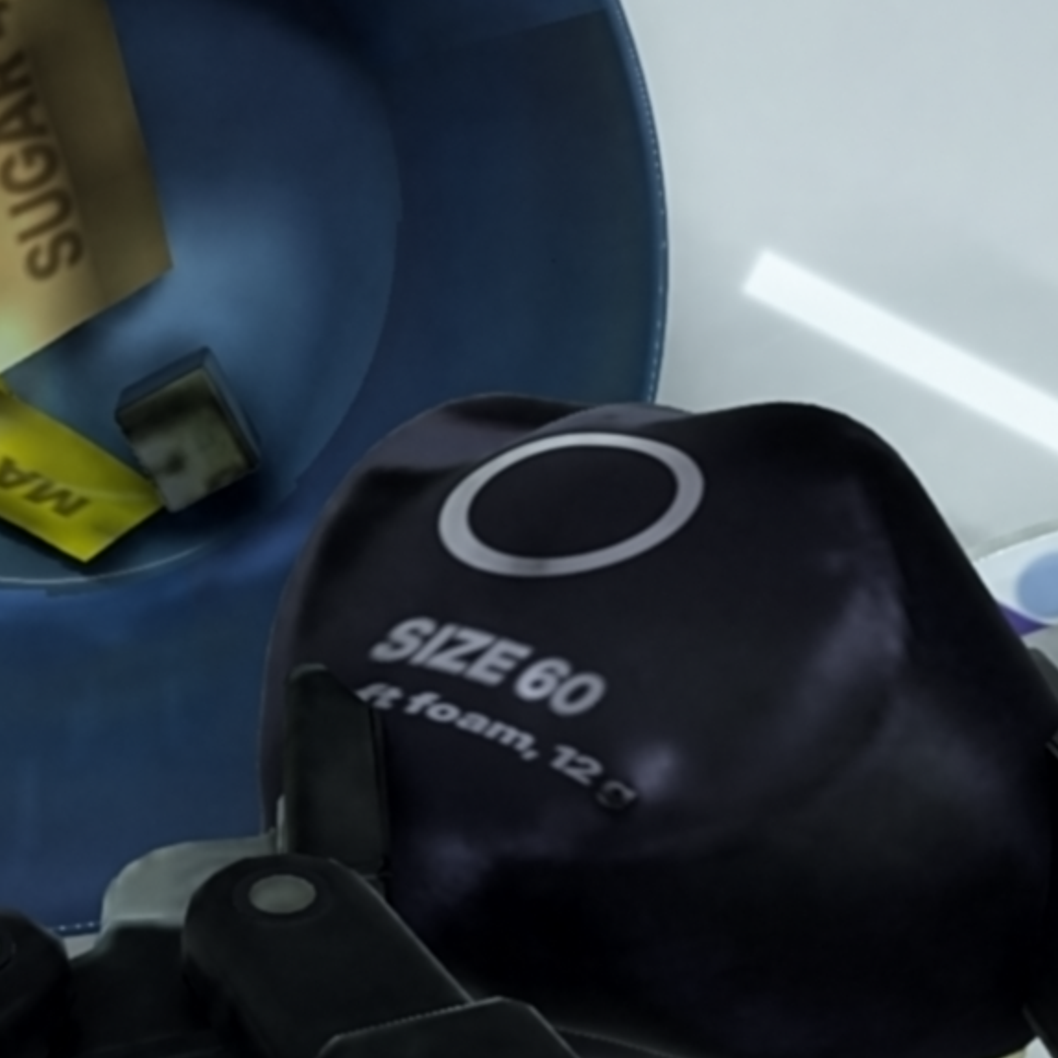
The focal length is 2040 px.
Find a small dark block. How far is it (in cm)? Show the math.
Pixel: (183, 424)
Edge pixels: (155, 370), (220, 488)
Apparent span = √((220 - 155)² + (488 - 370)²) = 135 px
Real span ≈ 2.2 cm
Depth = focal length × real span / apparent span = 2040 × 2.2 / 135 = 33.2 cm
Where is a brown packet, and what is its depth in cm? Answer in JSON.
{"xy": [23, 172], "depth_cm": 29.7}
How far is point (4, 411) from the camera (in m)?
0.31
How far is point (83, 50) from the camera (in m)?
0.30
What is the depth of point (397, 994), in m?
0.11
